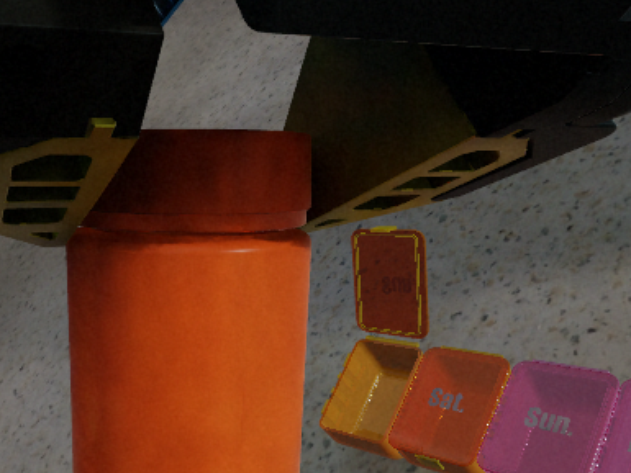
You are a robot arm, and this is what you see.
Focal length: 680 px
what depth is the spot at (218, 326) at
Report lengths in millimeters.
122 millimeters

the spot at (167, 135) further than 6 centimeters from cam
Yes

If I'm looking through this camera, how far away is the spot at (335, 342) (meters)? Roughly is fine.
0.29 meters

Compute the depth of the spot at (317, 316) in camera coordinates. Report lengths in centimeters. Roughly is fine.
31 centimeters

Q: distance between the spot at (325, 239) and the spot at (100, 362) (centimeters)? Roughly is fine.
22 centimeters

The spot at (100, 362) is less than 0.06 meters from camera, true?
No

